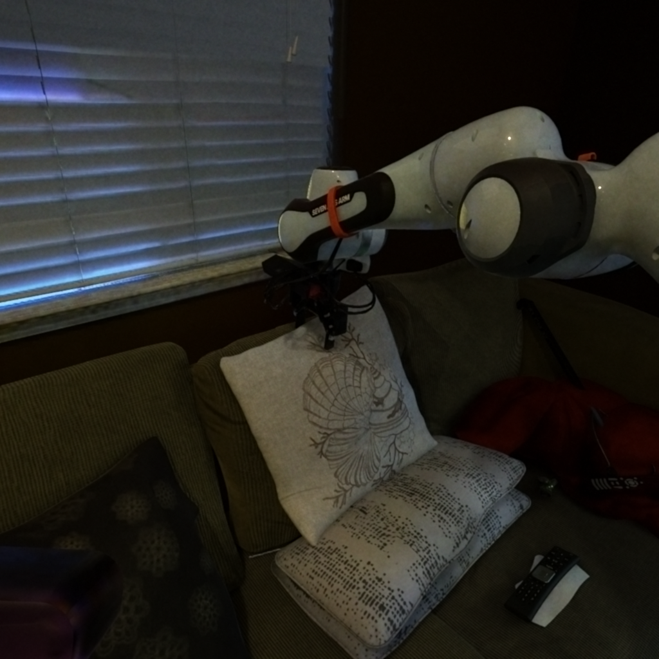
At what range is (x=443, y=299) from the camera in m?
1.313

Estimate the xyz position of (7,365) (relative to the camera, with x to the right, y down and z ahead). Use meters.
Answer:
(-0.695, 0.078, 1.051)

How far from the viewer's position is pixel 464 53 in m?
1.582

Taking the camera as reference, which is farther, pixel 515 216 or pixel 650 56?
pixel 650 56

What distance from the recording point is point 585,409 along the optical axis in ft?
4.291

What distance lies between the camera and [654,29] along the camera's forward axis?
5.605ft

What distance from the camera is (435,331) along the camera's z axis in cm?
129.2

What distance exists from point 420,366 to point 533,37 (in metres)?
1.347

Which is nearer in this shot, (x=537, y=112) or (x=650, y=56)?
(x=537, y=112)

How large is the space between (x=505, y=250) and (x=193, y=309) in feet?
3.322

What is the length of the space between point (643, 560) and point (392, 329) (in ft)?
2.331

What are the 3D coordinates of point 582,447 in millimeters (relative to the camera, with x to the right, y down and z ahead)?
(653, 305, 1257)

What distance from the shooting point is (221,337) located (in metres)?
1.371

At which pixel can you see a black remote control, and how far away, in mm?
(535,591), 939 mm

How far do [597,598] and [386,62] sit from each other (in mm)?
1412

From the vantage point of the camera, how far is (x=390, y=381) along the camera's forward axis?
1.057m

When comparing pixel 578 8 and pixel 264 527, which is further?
pixel 578 8

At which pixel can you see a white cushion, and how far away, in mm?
[311,412], 931 mm

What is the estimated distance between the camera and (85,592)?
0.469 ft
